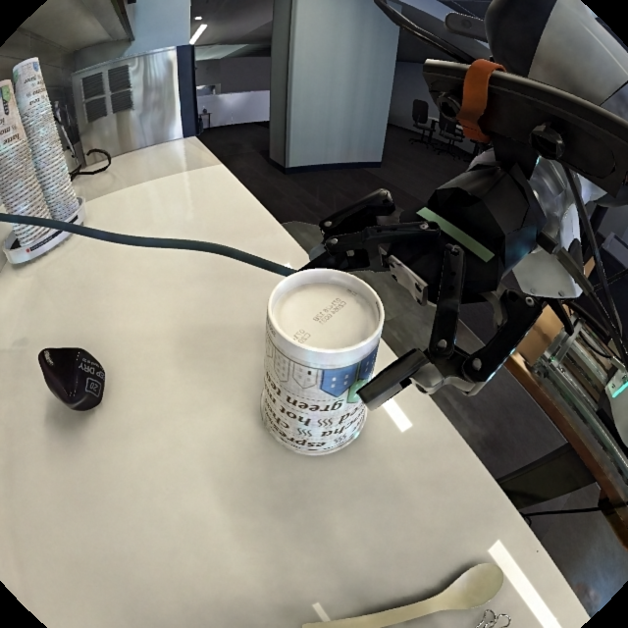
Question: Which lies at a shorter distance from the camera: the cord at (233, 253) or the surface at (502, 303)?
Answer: surface at (502, 303)

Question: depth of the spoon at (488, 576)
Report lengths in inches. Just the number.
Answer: 4.5

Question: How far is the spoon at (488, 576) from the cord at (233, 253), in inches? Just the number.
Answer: 13.3

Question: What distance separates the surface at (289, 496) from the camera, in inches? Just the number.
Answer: 6.8

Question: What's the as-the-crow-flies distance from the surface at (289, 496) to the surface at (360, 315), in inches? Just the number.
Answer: 5.4

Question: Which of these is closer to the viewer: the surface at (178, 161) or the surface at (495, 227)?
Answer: surface at (495, 227)

